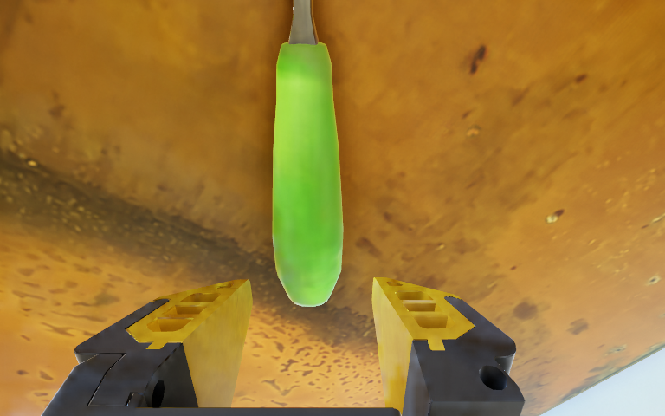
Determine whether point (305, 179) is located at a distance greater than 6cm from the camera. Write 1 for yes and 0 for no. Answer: 1
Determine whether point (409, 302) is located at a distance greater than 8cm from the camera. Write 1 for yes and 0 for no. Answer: 1
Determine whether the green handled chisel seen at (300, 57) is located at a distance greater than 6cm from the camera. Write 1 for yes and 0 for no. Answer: 1
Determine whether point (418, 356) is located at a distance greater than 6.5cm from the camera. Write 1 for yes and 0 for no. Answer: 1
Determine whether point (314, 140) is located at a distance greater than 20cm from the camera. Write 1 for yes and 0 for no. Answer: 0
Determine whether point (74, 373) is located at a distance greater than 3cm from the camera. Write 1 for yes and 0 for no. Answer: 1
